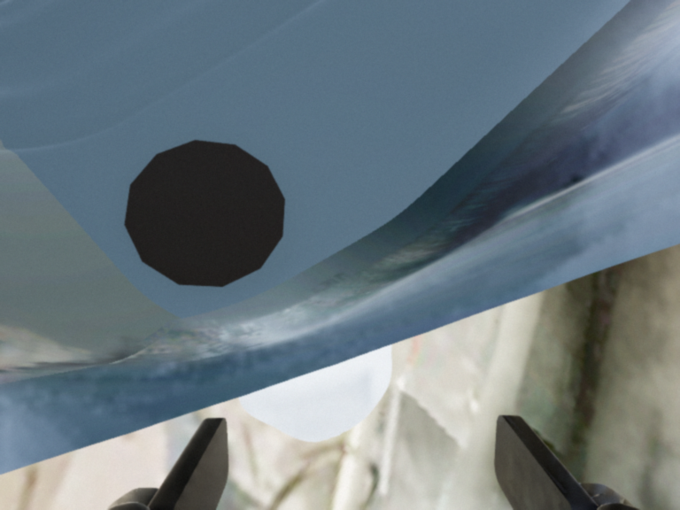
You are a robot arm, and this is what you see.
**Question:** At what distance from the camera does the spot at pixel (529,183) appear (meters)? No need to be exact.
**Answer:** The depth of the spot at pixel (529,183) is 0.12 meters.

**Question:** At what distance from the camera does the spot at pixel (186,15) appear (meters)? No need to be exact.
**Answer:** In camera coordinates, the spot at pixel (186,15) has a depth of 0.17 meters.

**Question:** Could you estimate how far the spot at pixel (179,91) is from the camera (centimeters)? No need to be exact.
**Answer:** The distance between the lens and the spot at pixel (179,91) is 17 centimeters.

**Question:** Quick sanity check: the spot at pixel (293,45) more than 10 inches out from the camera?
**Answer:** no

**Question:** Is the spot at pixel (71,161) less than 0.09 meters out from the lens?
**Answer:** no

